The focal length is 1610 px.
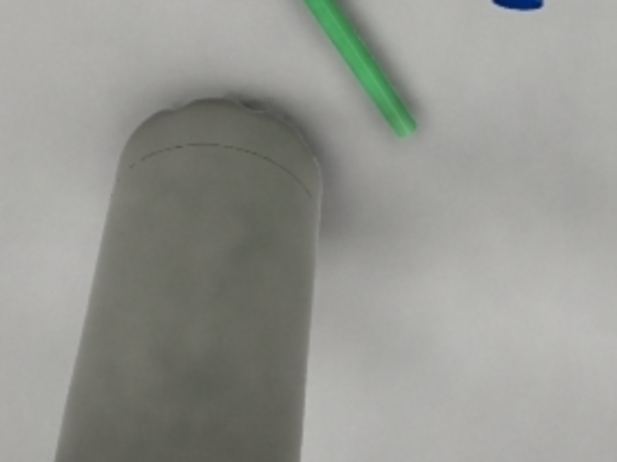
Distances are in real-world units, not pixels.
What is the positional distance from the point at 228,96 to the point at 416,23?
7.1 centimetres

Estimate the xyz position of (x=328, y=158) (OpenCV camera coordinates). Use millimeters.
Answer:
(7, -25, 558)

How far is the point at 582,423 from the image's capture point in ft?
2.156

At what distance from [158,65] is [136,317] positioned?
101 millimetres

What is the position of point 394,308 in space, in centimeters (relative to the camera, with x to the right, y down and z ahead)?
(3.3, 2.9, 61.2)

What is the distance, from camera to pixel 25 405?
0.670 m

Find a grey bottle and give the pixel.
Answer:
(173, 368)

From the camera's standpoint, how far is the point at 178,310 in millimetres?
469

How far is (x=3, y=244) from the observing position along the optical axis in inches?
23.63

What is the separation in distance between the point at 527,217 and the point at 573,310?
2.13 inches

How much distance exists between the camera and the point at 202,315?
1.535ft

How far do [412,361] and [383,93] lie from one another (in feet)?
0.483

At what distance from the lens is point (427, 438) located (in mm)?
671

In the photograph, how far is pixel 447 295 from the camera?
605 millimetres

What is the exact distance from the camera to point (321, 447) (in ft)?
2.229
